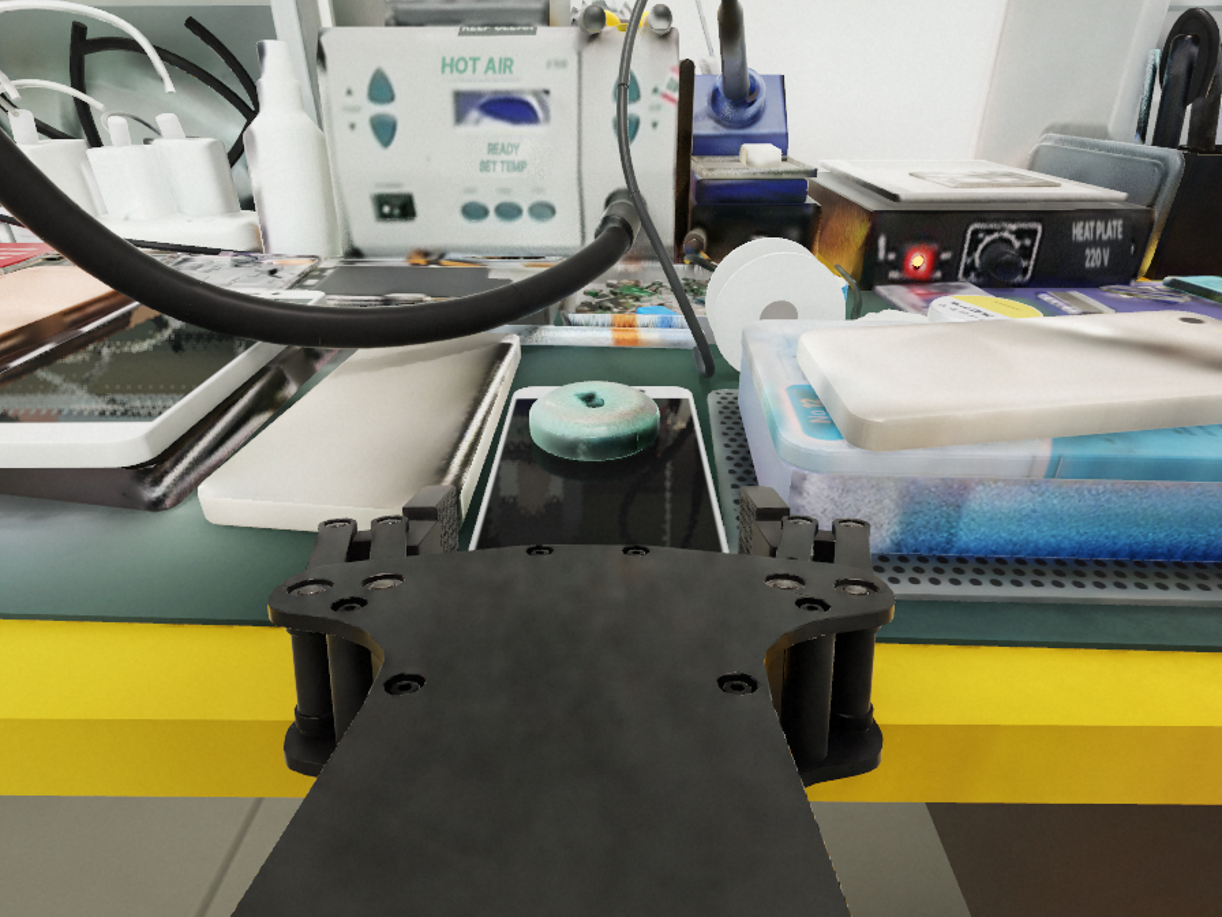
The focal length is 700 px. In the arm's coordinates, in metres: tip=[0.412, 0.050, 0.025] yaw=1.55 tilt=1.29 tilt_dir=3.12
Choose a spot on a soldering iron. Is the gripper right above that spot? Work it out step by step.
Soldering iron: at (731, 11)
Going straight down, the gripper lands at: (598, 556)
Error right in the picture ≈ 0.064 m
Error up in the picture ≈ 0.290 m
Picture right, in the arm's axes = (cos(yaw), sin(yaw)) = (cos(1.55), sin(1.55)) = (0.021, 1.000)
Picture up, in the arm's axes = (-sin(yaw), cos(yaw)) = (-1.000, 0.021)
Move = error right · picture right + error up · picture up = 0.064 · (0.021, 1.000) + 0.290 · (-1.000, 0.021) = (-0.289, 0.070) m
Target = tip + move = (0.412, 0.050) + (-0.289, 0.070) = (0.123, 0.120) m
Distance to move = √((-0.289)² + 0.070²) = 0.297 m
Lined up (within 0.02 m)? 0.297 ≥ 0.02, so no
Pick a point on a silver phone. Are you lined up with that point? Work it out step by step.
Silver phone: at (1087, 388)
Going straight down, the gripper lands at: (598, 556)
Error right in the picture ≈ 0.127 m
Error up in the picture ≈ 0.027 m
Picture right, in the arm's axes = (cos(yaw), sin(yaw)) = (cos(1.55), sin(1.55)) = (0.021, 1.000)
Picture up, in the arm's axes = (-sin(yaw), cos(yaw)) = (-1.000, 0.021)
Move = error right · picture right + error up · picture up = 0.127 · (0.021, 1.000) + 0.027 · (-1.000, 0.021) = (-0.024, 0.128) m
Target = tip + move = (0.412, 0.050) + (-0.024, 0.128) = (0.388, 0.178) m
Distance to move = √((-0.024)² + 0.128²) = 0.130 m
Lined up (within 0.02 m)? 0.130 ≥ 0.02, so no
